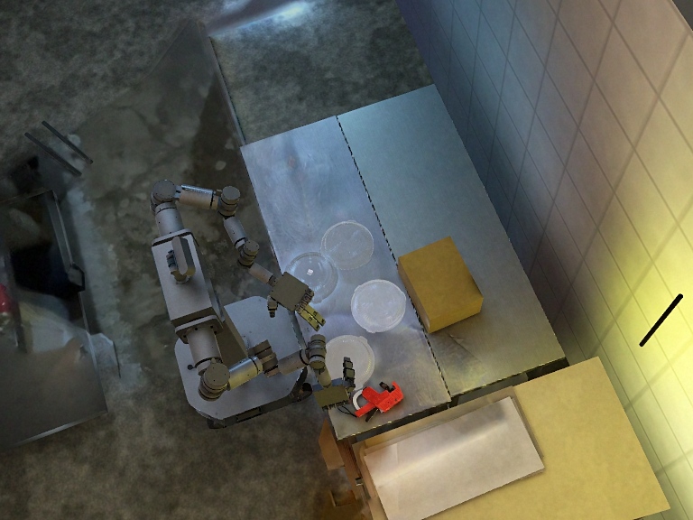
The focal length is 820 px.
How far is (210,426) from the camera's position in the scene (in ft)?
13.965

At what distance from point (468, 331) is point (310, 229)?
879 millimetres

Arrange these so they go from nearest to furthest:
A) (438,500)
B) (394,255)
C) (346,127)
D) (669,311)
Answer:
(669,311) < (438,500) < (394,255) < (346,127)

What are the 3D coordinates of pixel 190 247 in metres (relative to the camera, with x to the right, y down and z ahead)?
(-0.605, -0.047, 3.184)

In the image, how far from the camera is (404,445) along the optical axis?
3422mm

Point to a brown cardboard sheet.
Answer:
(422, 422)

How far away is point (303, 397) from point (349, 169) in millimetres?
1258

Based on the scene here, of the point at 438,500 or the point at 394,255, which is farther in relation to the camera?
the point at 394,255

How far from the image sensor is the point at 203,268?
323.3cm

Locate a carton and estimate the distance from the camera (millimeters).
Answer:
(439, 307), 3466 millimeters

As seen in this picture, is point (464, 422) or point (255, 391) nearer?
point (464, 422)

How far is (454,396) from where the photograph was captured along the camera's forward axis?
11.470ft

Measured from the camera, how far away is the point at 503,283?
12.065 ft

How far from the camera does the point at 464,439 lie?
3.415 meters

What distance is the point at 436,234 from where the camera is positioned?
380.3 centimetres

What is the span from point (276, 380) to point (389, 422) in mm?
767

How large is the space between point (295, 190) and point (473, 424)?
4.541 feet

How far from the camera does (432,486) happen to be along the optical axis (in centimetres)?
334.6

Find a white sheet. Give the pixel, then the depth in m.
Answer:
(423,459), 3.392 m

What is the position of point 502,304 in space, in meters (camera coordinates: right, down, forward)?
(0.692, 0.198, 3.638)
